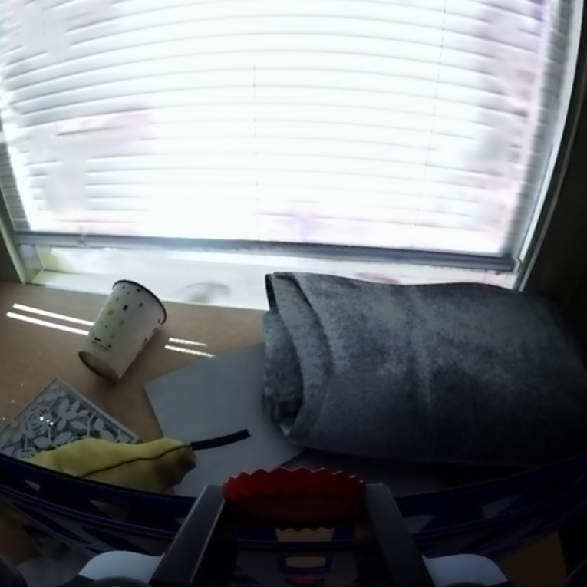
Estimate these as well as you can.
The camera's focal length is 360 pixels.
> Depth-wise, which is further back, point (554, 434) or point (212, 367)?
It's point (212, 367).
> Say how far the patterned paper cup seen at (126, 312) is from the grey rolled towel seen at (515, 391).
Estimated: 0.437m.
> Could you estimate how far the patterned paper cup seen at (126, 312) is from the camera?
I'd say 0.406m.
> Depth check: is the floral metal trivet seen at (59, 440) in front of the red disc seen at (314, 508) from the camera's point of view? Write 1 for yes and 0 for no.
0
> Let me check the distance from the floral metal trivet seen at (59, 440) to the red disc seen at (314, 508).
It's about 0.349m.
